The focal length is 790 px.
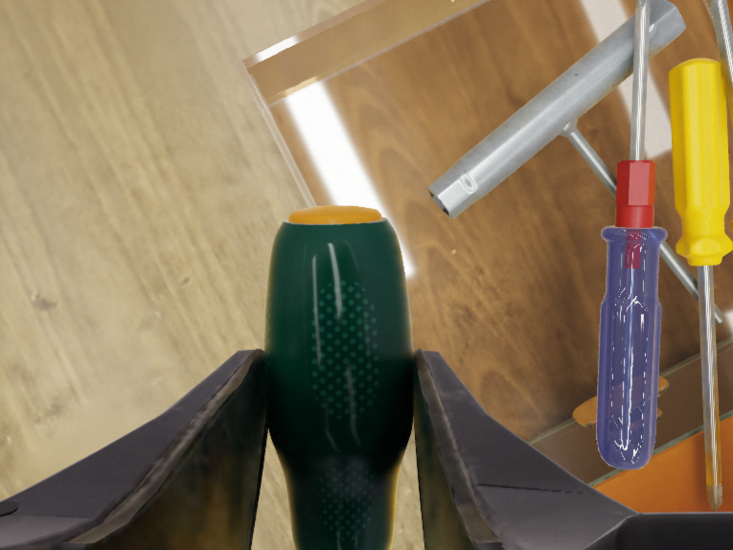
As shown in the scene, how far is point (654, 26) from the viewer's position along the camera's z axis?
26.1 centimetres

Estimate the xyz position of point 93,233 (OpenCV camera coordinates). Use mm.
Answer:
(-122, -19, 354)

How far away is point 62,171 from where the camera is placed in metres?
0.352

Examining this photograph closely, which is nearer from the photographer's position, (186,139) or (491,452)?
(491,452)

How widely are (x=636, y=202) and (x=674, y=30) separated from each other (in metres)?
0.059

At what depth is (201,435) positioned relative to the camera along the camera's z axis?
0.328 feet

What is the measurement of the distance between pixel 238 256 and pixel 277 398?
0.756 ft

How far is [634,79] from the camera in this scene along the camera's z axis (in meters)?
0.260

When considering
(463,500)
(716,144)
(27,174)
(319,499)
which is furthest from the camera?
(27,174)

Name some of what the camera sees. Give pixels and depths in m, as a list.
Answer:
- green screwdriver [352, 257]: 0.128 m
- yellow screwdriver [698, 189]: 0.266 m

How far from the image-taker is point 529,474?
3.37 inches

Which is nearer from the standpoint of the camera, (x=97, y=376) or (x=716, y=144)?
(x=716, y=144)

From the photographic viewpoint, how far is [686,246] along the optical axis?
10.65 inches

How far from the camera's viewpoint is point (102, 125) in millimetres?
352

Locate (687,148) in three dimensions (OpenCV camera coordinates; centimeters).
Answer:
(10.8, -4.3, 26.6)

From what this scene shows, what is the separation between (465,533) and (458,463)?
19 mm

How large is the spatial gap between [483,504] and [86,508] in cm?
3.8

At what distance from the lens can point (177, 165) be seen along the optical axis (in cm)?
35.4
